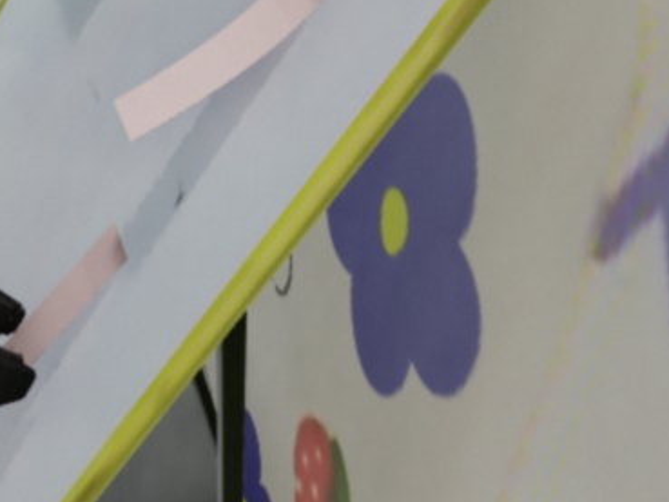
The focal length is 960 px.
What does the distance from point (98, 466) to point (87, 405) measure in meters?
0.02

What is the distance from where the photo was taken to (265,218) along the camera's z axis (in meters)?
0.24

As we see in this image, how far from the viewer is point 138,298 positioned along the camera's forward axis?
273mm

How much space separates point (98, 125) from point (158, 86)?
0.07m

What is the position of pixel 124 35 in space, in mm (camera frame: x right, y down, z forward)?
(-73, -75, 337)

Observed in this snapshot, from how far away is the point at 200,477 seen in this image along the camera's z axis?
17.94 inches

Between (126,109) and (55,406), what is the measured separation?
0.10 m

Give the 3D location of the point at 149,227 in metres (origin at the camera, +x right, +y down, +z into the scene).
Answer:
(-0.054, -0.007, 0.281)

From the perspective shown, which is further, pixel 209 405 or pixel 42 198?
pixel 209 405

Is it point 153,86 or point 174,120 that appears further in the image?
point 174,120

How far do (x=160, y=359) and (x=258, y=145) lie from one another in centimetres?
6.2

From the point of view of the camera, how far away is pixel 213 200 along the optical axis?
258 millimetres

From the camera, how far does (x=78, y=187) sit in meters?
0.33

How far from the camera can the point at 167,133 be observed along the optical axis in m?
0.29

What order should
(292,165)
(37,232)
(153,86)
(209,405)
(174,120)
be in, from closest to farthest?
(292,165), (153,86), (174,120), (37,232), (209,405)

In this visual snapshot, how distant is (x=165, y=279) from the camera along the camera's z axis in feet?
0.87

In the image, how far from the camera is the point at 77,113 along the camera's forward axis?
1.142 ft
